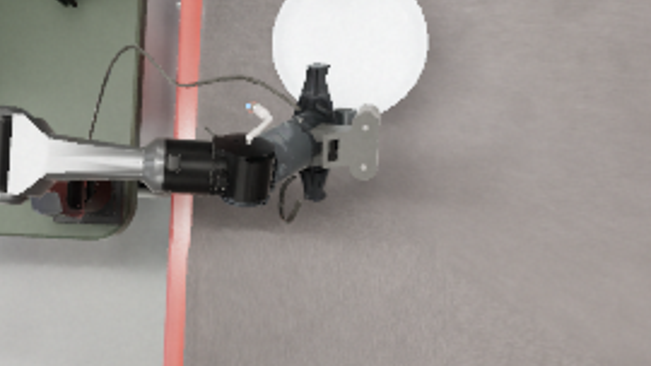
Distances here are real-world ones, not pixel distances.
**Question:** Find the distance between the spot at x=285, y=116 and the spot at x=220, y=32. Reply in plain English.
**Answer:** The actual distance between the spot at x=285, y=116 and the spot at x=220, y=32 is close to 0.15 meters.

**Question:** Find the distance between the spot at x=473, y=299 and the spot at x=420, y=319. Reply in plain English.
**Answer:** The actual distance between the spot at x=473, y=299 and the spot at x=420, y=319 is close to 0.08 meters.

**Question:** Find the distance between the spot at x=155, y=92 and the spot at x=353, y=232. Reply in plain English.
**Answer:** The actual distance between the spot at x=155, y=92 and the spot at x=353, y=232 is close to 0.65 meters.

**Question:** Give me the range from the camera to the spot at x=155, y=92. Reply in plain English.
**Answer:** The distance between the lens and the spot at x=155, y=92 is 1.67 meters.

